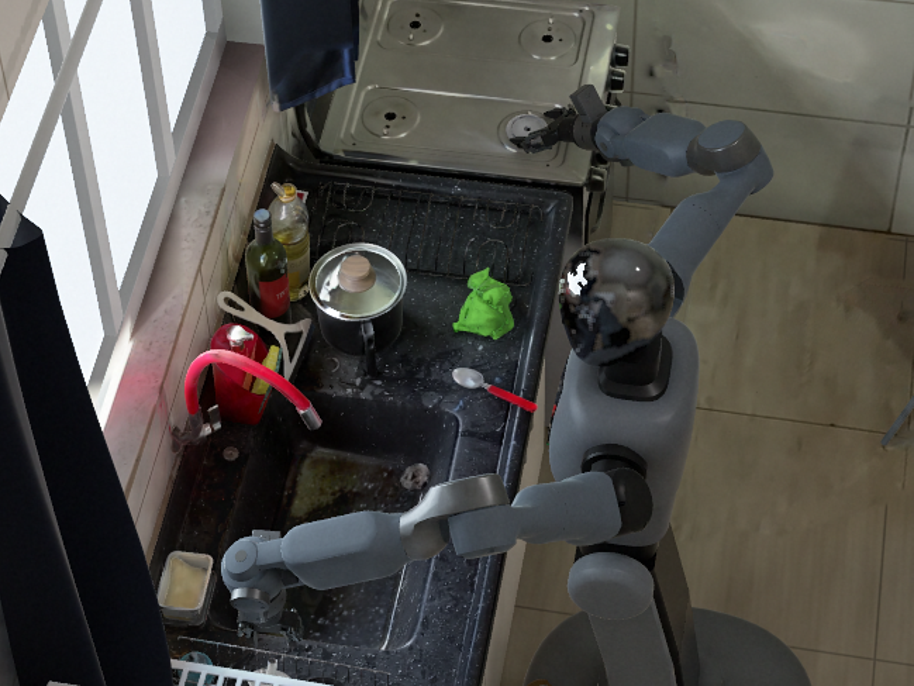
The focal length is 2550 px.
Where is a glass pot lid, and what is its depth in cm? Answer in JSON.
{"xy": [354, 279], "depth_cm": 448.6}
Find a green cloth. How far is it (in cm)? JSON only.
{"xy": [492, 297], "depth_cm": 457.7}
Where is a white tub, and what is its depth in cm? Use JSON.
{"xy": [182, 585], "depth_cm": 425.6}
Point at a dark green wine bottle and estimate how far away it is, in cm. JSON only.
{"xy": [271, 281], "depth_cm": 449.0}
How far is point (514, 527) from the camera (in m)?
3.62
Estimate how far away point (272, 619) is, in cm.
386.5
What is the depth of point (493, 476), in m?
3.62
